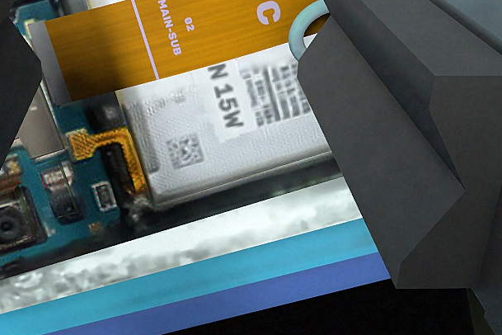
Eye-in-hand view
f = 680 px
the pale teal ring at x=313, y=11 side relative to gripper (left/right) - right
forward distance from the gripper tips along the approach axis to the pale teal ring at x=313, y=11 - 20 millimetres
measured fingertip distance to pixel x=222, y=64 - 30 millimetres
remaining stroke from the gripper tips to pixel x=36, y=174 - 18 millimetres
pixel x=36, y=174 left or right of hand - left
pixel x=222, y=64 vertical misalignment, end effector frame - down 17 millimetres
